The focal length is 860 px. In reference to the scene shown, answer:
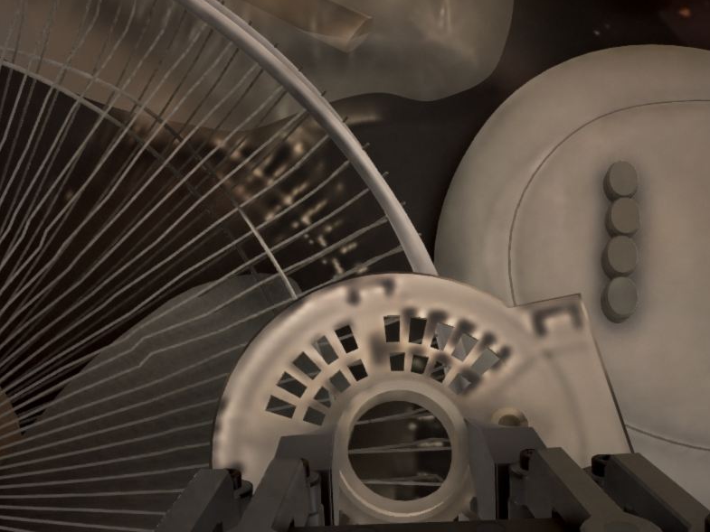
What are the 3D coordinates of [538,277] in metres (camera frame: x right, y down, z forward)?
(0.074, 0.005, 0.347)

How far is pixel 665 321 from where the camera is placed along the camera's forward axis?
0.338 meters

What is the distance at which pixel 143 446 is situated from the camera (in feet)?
1.050

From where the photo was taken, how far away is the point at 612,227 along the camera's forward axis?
342mm

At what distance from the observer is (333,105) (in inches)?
15.75

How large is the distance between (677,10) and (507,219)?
164 millimetres

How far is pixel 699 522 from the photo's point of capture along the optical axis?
0.395 ft

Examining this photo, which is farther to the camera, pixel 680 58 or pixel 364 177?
pixel 680 58

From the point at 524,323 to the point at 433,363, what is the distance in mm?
28

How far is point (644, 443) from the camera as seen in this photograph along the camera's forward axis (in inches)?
13.39

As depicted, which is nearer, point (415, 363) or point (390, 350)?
point (390, 350)

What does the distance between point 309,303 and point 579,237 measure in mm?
145

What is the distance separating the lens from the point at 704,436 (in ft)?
1.107

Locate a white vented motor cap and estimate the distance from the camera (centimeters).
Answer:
[538, 357], 24.3 centimeters

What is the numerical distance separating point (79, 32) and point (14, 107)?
4.0cm

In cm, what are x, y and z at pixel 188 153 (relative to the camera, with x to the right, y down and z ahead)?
(-7.5, -5.1, 38.6)

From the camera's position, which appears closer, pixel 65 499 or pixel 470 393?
pixel 470 393

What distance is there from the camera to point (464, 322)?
24.6 cm
